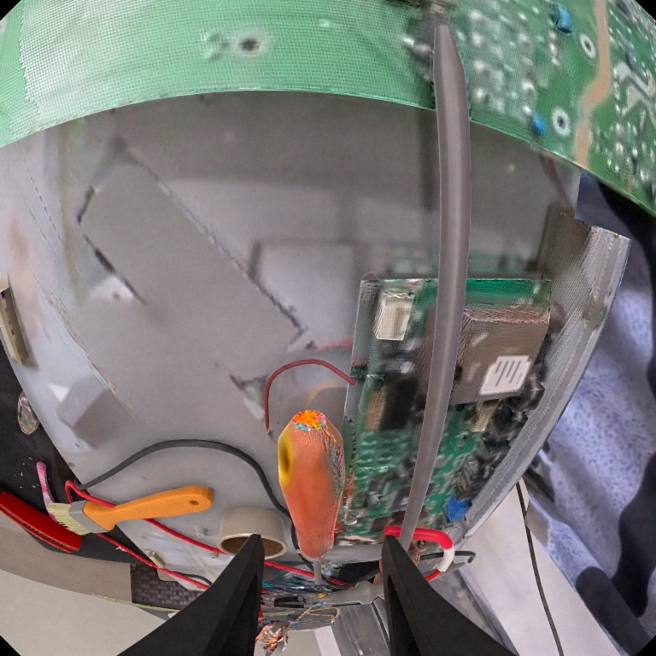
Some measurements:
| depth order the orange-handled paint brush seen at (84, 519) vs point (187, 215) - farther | the orange-handled paint brush seen at (84, 519) |
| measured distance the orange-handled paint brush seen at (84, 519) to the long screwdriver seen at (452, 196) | 289 millimetres |
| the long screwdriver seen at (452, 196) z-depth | 54 millimetres |
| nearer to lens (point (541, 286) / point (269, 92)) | point (269, 92) |
